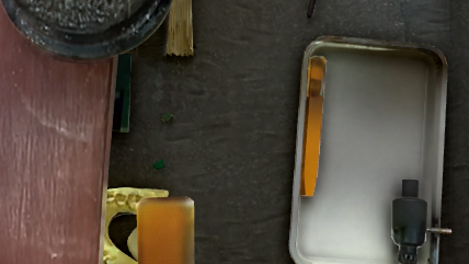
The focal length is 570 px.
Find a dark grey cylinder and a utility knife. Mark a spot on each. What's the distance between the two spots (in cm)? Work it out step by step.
Dark grey cylinder: pixel (409, 222), depth ≈ 34.7 cm
Utility knife: pixel (308, 165), depth ≈ 36.2 cm
Offset across the image ≈ 6.7 cm
Depth offset = 36.2 - 34.7 = 1.5 cm
Straight-line distance = √(offset across the image² + depth offset²) = √(6.7² + 1.5²) = 6.9 cm
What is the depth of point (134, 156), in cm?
37.0
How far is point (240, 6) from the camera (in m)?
0.386
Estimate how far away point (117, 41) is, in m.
0.203
